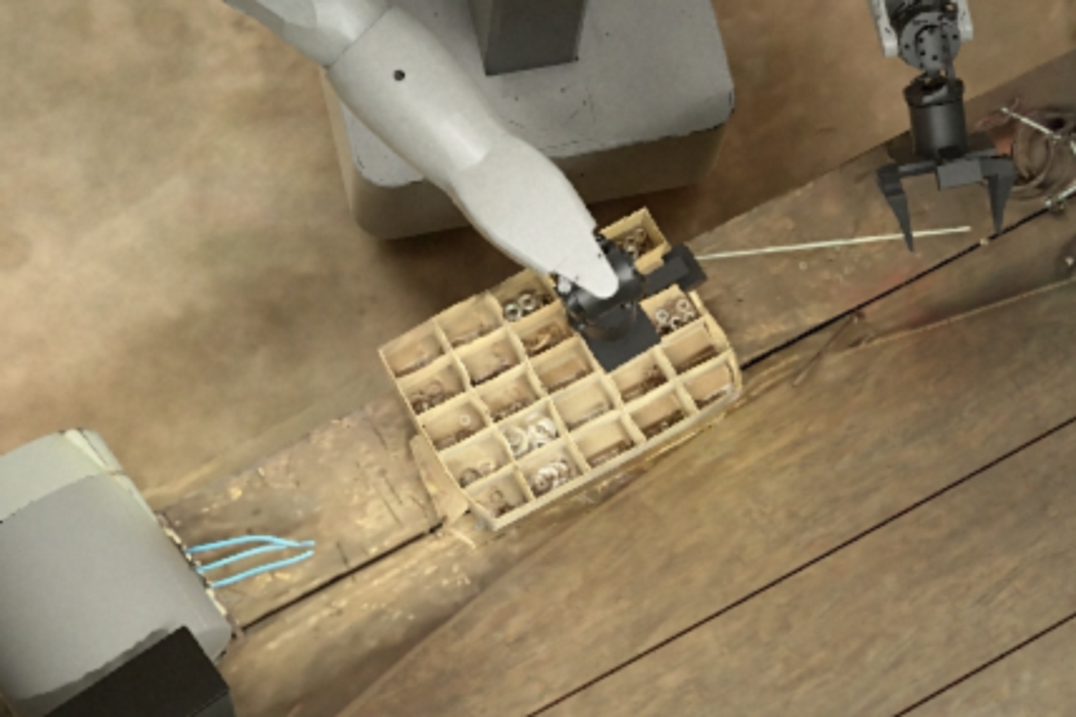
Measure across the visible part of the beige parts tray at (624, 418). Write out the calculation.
Actual span ≈ 23.2 cm
Edge pixels: (505, 281), (605, 471)
Apparent span = √((605 - 505)² + (471 - 281)²) = 215 px
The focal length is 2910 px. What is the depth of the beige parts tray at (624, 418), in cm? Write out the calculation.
Distance = focal length · actual span / apparent span = 2910 · 23.2 / 215 = 314.0 cm
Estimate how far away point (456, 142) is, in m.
2.686
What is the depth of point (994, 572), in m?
3.012
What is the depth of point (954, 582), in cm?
300.3
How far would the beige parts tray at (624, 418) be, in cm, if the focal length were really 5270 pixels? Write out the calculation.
Distance = focal length · actual span / apparent span = 5270 · 23.2 / 215 = 568.7 cm
